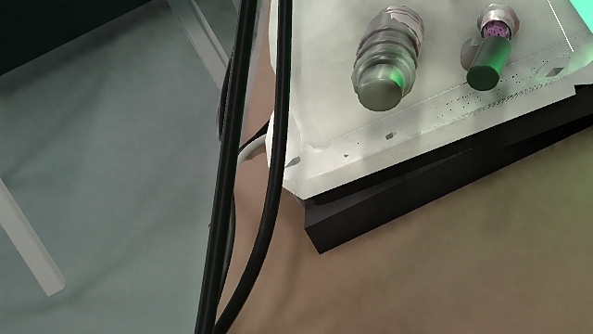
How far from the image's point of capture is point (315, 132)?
3.159 ft

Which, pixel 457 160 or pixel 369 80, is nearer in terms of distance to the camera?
pixel 369 80

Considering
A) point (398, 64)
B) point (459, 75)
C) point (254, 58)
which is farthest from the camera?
point (254, 58)

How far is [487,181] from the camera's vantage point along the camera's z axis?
3.040ft

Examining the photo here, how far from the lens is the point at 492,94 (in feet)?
3.026

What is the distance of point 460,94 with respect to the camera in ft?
3.079

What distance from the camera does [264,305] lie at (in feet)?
3.063

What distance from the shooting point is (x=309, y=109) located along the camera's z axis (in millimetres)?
956

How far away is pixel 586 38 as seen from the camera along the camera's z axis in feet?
3.010

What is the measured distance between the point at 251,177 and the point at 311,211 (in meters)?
0.118

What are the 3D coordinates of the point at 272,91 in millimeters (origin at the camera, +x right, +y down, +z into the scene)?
(-13, -41, 1162)

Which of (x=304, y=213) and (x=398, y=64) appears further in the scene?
(x=304, y=213)

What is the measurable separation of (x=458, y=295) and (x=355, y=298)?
0.060 m

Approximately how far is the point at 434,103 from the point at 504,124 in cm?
3.9

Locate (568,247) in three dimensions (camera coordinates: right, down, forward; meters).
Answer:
(0.105, 0.031, 0.838)

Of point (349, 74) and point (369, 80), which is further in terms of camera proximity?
point (349, 74)

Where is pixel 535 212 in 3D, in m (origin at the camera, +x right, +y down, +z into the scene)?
(0.097, 0.019, 0.878)

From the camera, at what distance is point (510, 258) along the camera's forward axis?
0.855 meters

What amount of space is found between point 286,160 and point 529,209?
0.143 m

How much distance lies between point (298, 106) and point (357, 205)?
0.179 ft

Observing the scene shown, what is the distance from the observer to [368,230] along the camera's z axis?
94.4cm

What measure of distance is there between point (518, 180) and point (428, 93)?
0.061m

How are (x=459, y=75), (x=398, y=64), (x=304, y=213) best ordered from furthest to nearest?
(x=304, y=213)
(x=459, y=75)
(x=398, y=64)
